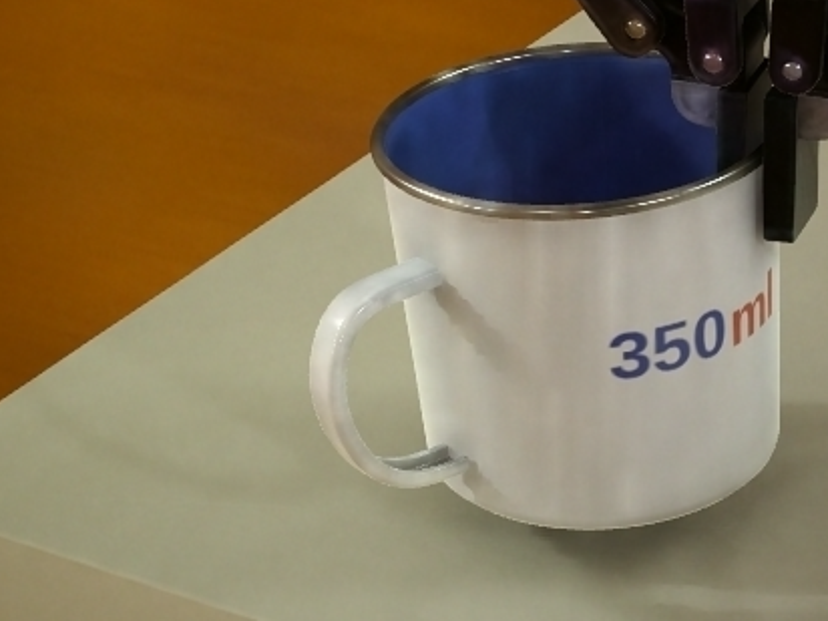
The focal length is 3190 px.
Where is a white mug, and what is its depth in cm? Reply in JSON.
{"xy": [628, 316], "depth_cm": 72.3}
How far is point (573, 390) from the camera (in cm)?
73.3
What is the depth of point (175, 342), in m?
0.89
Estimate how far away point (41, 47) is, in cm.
192.0
